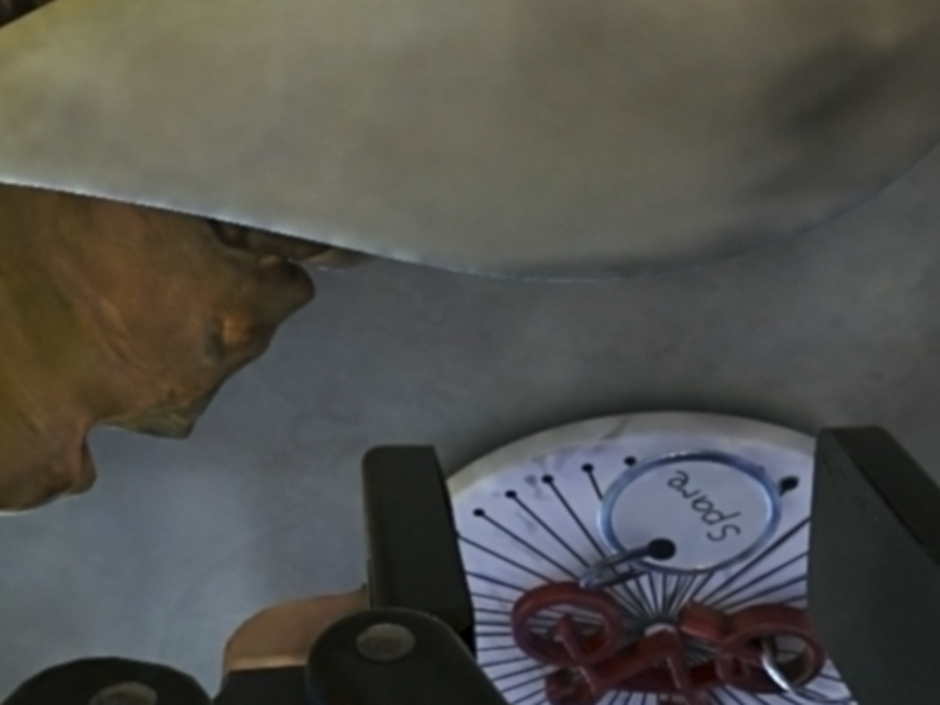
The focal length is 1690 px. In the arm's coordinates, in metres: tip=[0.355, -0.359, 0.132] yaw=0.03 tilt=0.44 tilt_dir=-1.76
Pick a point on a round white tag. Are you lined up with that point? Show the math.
Round white tag: pixel (692, 488)
Where the gripper would land: (586, 33)
Error right in the image ≈ 0.025 m
Error up in the image ≈ -0.082 m
Image right, in the arm's axes = (cos(yaw), sin(yaw)) = (cos(0.03), sin(0.03)) = (1.000, 0.030)
Image up, in the arm's axes = (-sin(yaw), cos(yaw)) = (-0.030, 1.000)
Move = error right × image right + error up × image up = 0.025 × (1.000, 0.030) + (-0.082) × (-0.030, 1.000) = (0.027, -0.081) m
Goal = tip + move = (0.355, -0.359) + (0.027, -0.081) = (0.382, -0.440) m
Distance to move = √(0.027² + (-0.081)²) = 0.085 m
Lined up (within 0.02 m)? 0.085 ≥ 0.02, so no
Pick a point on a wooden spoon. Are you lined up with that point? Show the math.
Wooden spoon: pixel (600, 123)
Where the gripper would land: (586, 33)
Error right in the image ≈ -0.002 m
Error up in the image ≈ 0.020 m, after correcting for the viewing angle (in raw pixels, the point is below the landing spot)
Image right, in the arm's axes = (cos(yaw), sin(yaw)) = (cos(0.03), sin(0.03)) = (1.000, 0.030)
Image up, in the arm's axes = (-sin(yaw), cos(yaw)) = (-0.030, 1.000)
Move = error right × image right + error up × image up = -0.002 × (1.000, 0.030) + 0.020 × (-0.030, 1.000) = (-0.003, 0.020) m
Goal = tip + move = (0.355, -0.359) + (-0.003, 0.020) = (0.352, -0.339) m
Distance to move = √((-0.003)² + 0.020²) = 0.02022 m
Lined up (within 0.02 m)? 0.02022 ≥ 0.02, so no
